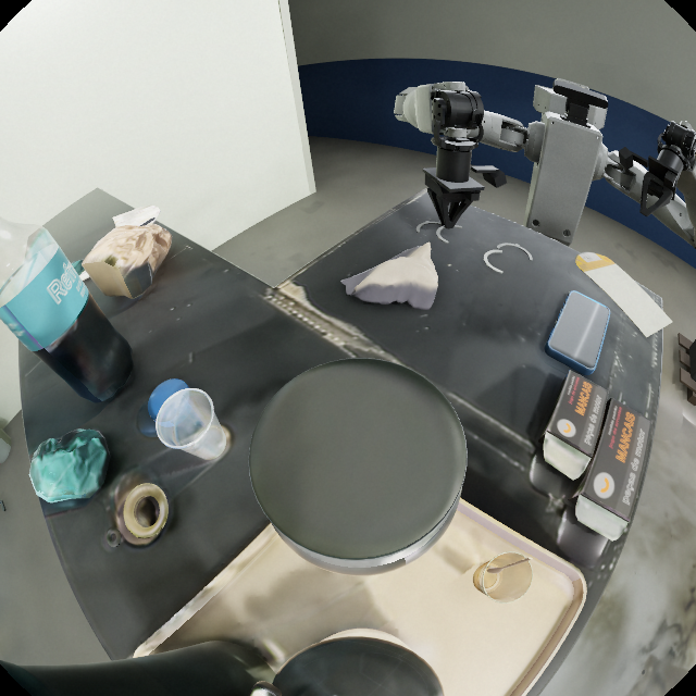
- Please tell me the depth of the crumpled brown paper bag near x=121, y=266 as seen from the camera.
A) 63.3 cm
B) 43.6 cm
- B
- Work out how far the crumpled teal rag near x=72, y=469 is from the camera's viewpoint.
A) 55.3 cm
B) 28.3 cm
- B
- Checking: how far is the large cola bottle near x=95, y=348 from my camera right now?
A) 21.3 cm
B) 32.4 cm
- B
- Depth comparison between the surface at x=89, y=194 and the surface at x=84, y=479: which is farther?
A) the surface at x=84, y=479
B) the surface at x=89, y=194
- B
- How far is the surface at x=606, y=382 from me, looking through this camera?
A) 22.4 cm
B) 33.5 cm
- B
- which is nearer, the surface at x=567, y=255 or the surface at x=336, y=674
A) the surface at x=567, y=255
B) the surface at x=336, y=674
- B
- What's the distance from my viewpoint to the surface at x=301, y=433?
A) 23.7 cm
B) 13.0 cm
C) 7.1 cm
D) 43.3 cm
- B
